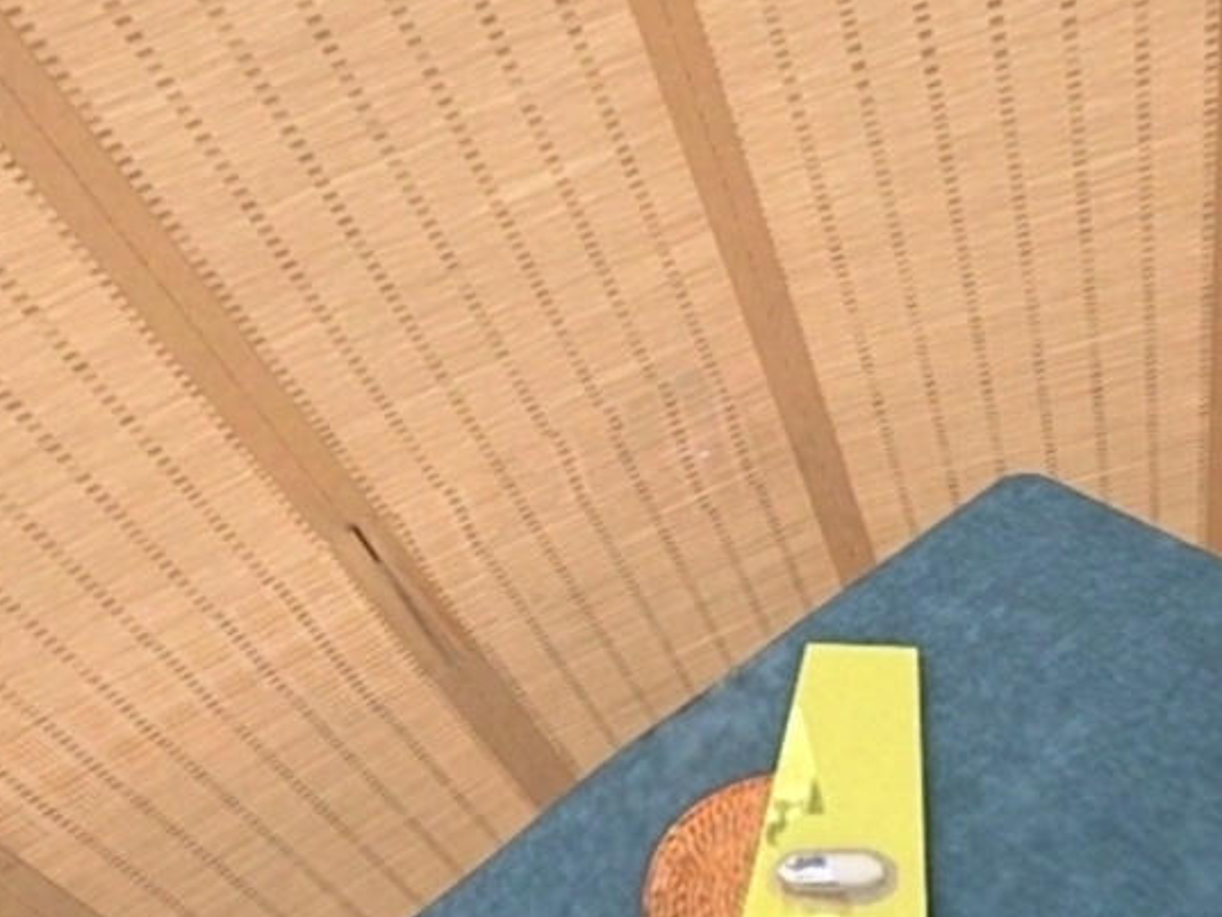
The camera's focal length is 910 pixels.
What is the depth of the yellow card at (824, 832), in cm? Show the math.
True size ≈ 9.1 cm
Endpoints: (762, 832), (923, 832)
Size in pixels = 923 - 762 = 161 px
Distance = focal length * true size / size in pixels = 910 * 9.1 / 161 = 51.4 cm
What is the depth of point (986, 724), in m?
0.557
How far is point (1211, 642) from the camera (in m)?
0.554
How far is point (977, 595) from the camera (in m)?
0.635
